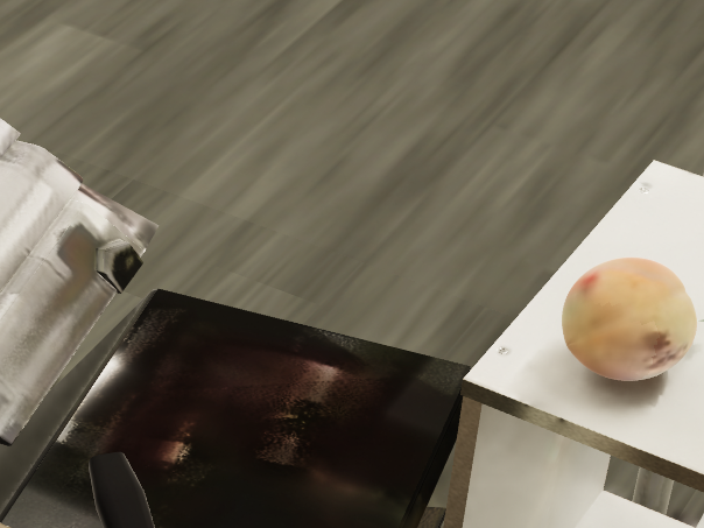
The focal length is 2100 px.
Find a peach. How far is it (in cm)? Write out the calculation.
Location: (638, 322)
Edge pixels: (569, 349), (685, 291)
Span in the image = √((685 - 569)² + (349 - 291)²) = 130 px
Physical span ≈ 7.5 cm
Depth = focal length × physical span / span in the image = 2100 × 7.5 / 130 = 121.2 cm
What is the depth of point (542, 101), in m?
3.12
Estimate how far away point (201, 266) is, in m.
2.79
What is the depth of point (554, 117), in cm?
309.0
